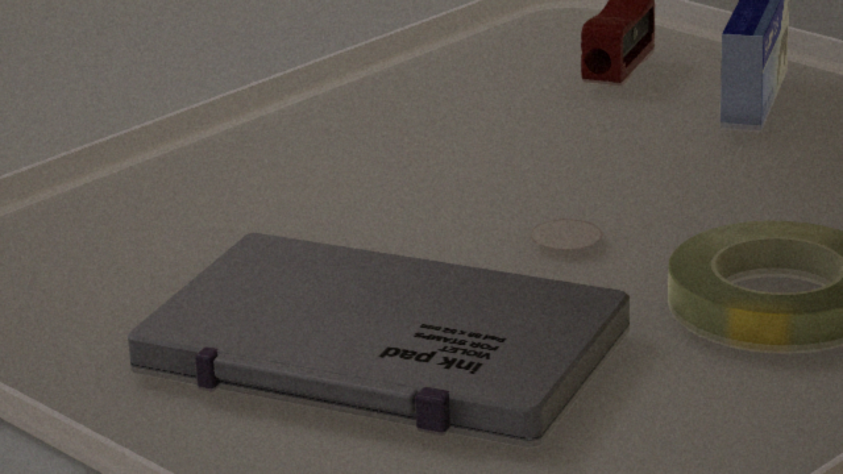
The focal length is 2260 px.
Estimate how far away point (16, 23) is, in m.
0.756
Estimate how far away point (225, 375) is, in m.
0.504
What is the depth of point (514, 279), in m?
0.534
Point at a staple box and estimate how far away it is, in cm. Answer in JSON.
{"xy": [751, 80], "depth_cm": 63.1}
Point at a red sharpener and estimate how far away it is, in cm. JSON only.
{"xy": [622, 33], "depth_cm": 66.5}
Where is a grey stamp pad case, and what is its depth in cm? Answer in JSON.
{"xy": [524, 358], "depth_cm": 49.8}
